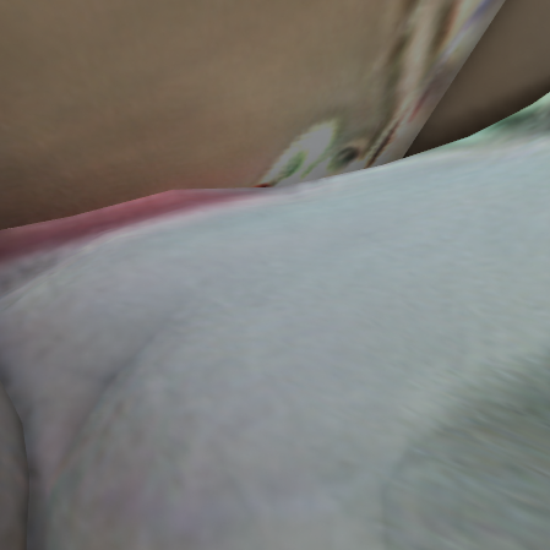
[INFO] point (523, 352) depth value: 3.5 centimetres
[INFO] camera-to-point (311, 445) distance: 3.0 centimetres
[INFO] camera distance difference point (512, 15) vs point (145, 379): 3.4 centimetres
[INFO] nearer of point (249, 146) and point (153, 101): Point (153, 101)
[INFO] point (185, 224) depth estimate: 5.2 centimetres
